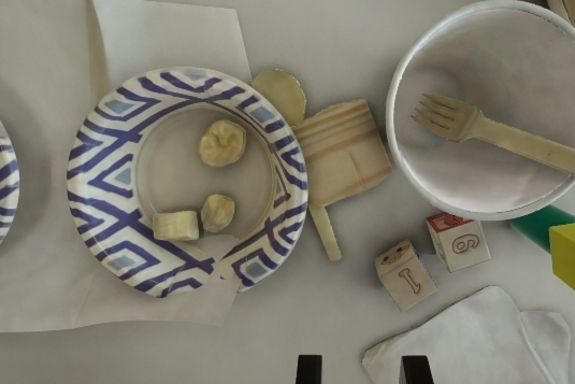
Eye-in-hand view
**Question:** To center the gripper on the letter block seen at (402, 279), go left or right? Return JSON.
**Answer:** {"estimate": "right"}

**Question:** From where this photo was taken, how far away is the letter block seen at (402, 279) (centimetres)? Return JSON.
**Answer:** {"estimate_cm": 23.9}

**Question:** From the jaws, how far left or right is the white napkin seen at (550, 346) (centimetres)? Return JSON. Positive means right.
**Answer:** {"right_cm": 16.0}

